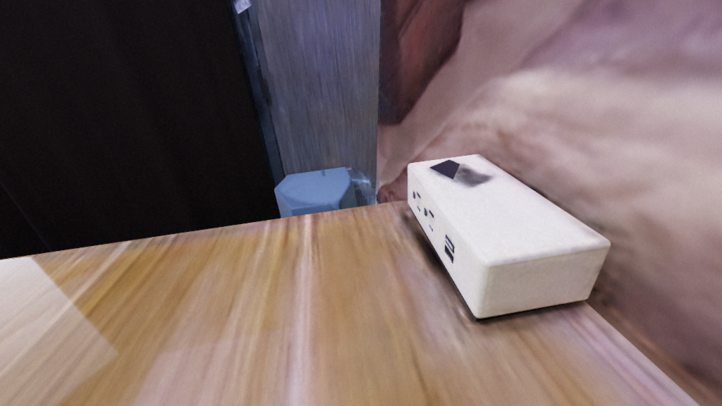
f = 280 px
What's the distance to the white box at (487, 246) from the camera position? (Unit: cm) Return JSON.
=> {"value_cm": 15.1}
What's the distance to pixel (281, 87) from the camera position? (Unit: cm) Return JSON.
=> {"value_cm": 137.6}
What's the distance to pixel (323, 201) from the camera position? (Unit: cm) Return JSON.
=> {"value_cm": 120.7}
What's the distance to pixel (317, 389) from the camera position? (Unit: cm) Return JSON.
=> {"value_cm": 14.1}
